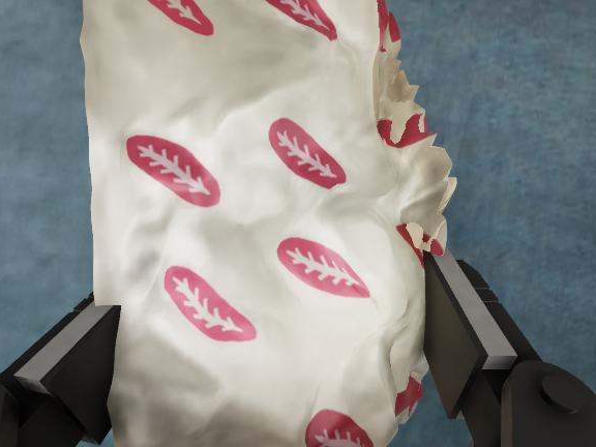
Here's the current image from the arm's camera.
Question: What's the length of the vector from the point at (16, 194) to the point at (84, 260), in cm? Digits only.
Answer: 5

Question: Compare the depth of the point at (497, 376) and the point at (322, 164); which is closer to the camera?
Answer: point at (497, 376)

Question: Tell me the distance from the viewpoint to the point at (449, 236). Give it in cm. Digits only.
Answer: 17

Question: How far does the point at (16, 194) lie from the point of view of this shot, in cm? Digits only.
Answer: 16

